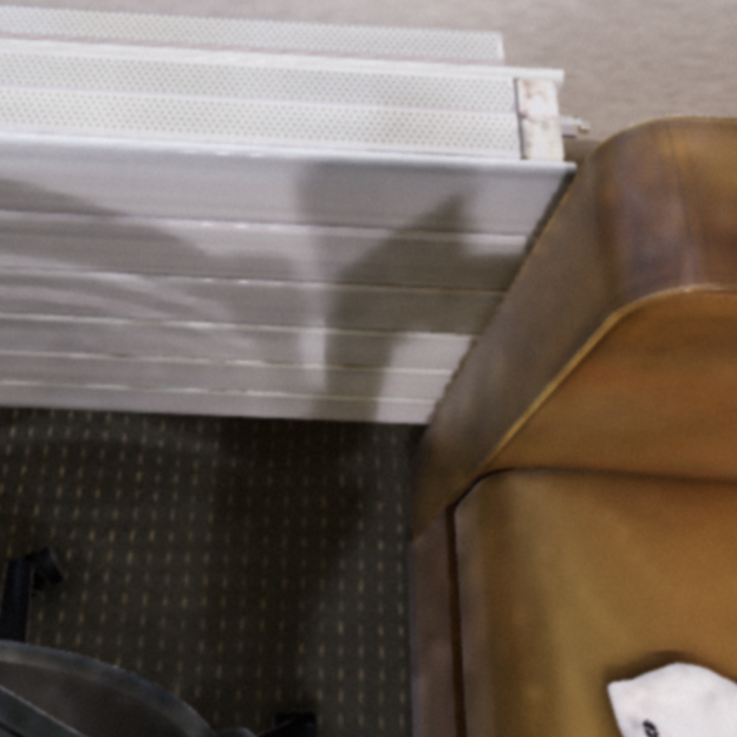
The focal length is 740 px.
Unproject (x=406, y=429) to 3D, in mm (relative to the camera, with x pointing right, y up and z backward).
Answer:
(52, -87, -1051)

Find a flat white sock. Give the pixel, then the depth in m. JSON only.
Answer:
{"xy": [720, 725], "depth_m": 0.485}

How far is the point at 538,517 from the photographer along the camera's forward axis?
0.570 metres

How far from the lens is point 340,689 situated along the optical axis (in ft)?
2.930

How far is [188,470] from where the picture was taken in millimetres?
984

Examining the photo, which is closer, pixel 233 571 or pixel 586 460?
pixel 586 460

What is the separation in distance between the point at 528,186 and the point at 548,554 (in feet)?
0.860

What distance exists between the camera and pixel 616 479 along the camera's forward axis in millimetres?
583

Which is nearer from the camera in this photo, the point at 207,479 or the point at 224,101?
the point at 224,101

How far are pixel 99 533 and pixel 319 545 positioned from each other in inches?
11.41

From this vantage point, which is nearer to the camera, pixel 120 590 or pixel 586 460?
pixel 586 460

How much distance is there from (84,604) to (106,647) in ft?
0.204

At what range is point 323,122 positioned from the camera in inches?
19.18

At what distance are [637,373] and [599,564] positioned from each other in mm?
178

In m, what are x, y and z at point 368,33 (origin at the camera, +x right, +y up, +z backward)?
(-0.002, 0.227, -0.525)

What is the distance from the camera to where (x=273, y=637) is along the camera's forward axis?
2.979 ft

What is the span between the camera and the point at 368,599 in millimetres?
944

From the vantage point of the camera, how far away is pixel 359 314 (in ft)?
2.128
